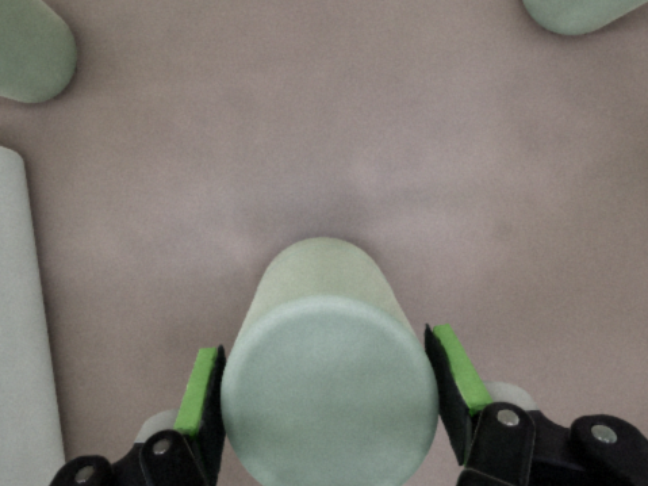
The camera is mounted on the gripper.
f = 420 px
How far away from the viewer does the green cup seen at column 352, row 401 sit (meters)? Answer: ~0.129 meters
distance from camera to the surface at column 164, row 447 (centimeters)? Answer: ~10.6 centimeters
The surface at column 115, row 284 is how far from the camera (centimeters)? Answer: ~28.6 centimeters
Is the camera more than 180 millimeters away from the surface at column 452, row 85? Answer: yes
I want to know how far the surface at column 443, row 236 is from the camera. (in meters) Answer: ~0.288 meters
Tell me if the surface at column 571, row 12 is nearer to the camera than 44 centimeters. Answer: yes
